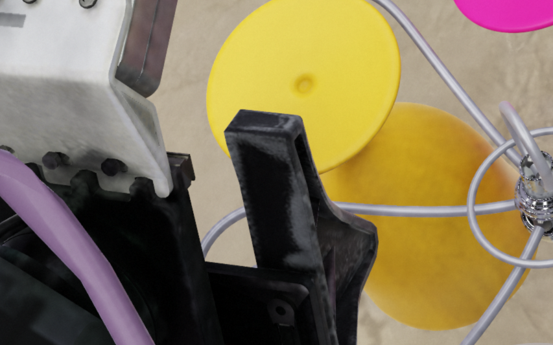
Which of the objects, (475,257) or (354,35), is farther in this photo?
(475,257)

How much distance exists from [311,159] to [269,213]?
0.02 m

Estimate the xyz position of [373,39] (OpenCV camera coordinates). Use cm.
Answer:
(3.5, -4.8, 78.2)

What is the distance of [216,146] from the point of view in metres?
1.24

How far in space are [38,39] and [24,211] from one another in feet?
0.36

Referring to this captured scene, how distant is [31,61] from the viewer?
598 millimetres

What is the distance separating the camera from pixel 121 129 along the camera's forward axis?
1.986 feet

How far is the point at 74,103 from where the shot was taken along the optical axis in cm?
60.2

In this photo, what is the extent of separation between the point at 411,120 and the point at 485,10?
2.88 inches

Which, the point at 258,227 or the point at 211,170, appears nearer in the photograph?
the point at 258,227

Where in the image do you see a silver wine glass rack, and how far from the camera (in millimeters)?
(550, 195), 744 millimeters

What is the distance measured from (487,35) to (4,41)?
2.126 ft

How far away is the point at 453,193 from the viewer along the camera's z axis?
0.85m

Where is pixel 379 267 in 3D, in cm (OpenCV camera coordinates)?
(4.1, 3.8, 86.3)

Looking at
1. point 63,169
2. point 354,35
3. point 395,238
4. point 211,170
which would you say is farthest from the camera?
point 211,170

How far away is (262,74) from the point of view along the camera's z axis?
31.36 inches

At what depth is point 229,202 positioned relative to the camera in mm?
1211

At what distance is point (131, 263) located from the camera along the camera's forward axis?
63.3cm
